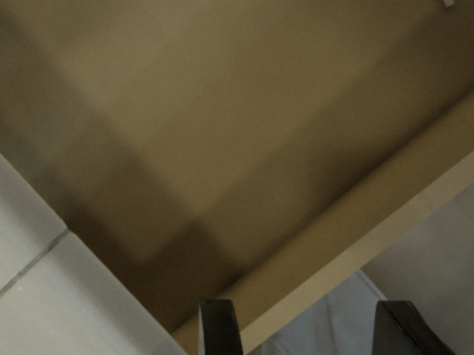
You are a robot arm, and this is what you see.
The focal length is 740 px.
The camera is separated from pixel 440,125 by 39.9 centimeters.
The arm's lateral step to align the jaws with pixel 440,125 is 12.0 centimeters to the right.
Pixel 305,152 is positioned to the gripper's right.
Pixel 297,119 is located 28.4 centimeters from the end effector's fingertips.
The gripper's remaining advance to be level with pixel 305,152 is 27.8 centimeters.
